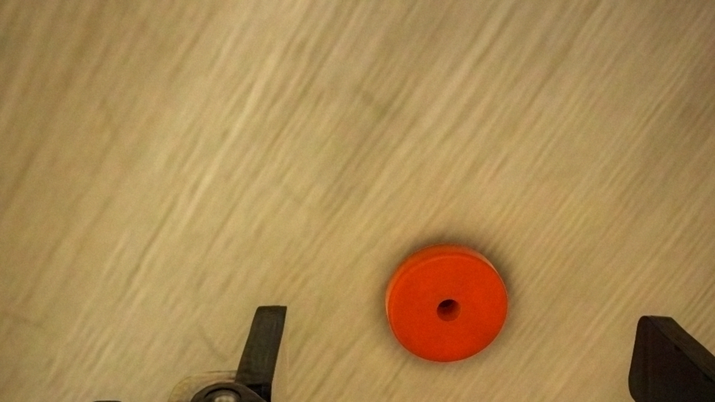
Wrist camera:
Operator: delta depth point (467, 102) vs point (672, 351)?
Robot: about 4.9 cm
Operator: Depth to point (383, 198), please.
Robot: about 19.7 cm
Operator: What's the camera depth reading for point (584, 285)?
Robot: about 20.9 cm
Operator: Please tell me the depth of point (651, 118) as seen from the camera.
Robot: about 19.4 cm
Operator: i need the depth for point (550, 187)
Robot: about 19.8 cm
